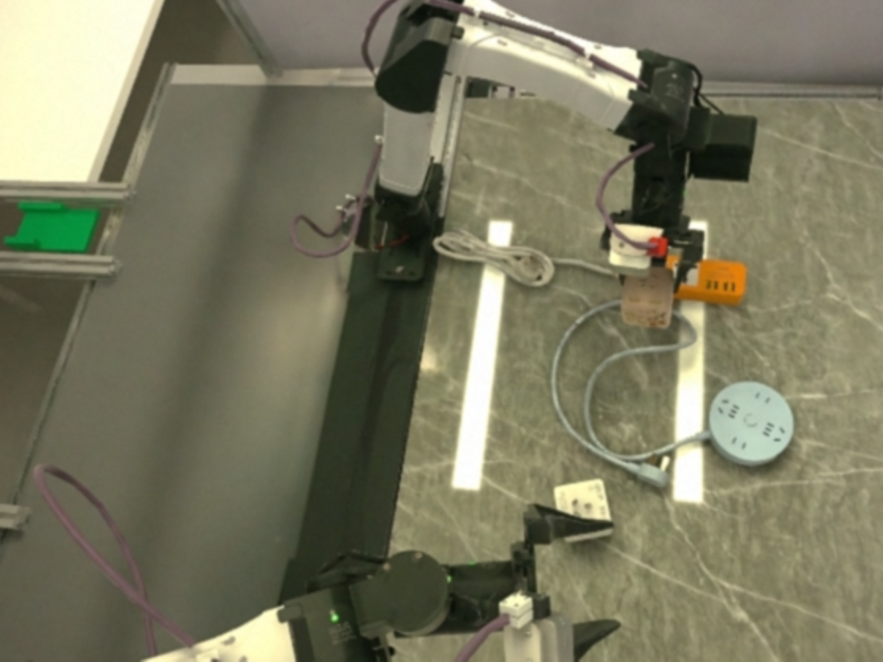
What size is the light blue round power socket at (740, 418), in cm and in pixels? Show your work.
True size ≈ 9.9 cm
Edges: (712, 403), (786, 443)
Size in the image = √((786 - 712)² + (443 - 403)²) = 84 px
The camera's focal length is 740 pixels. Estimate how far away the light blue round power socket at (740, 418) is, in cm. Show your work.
Depth = focal length · true size / size in the image = 740 · 9.9 / 84 = 87.2 cm
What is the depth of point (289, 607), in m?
0.598
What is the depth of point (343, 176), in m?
1.169
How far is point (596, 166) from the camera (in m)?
1.117
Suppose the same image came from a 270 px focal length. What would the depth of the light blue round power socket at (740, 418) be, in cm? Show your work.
Depth = focal length · true size / size in the image = 270 · 9.9 / 84 = 31.8 cm
